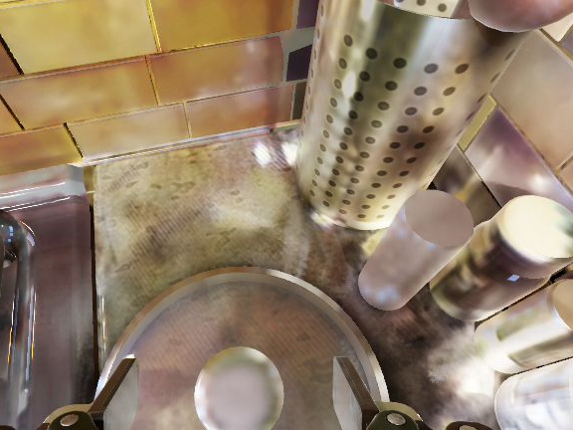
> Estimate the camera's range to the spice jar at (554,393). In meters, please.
0.21 meters
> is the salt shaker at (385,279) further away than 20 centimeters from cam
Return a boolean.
true
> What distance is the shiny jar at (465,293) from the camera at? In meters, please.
0.26 meters
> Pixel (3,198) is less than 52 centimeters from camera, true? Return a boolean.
true
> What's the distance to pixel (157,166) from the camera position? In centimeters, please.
34 centimeters
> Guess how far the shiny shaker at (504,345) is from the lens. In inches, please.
10 inches
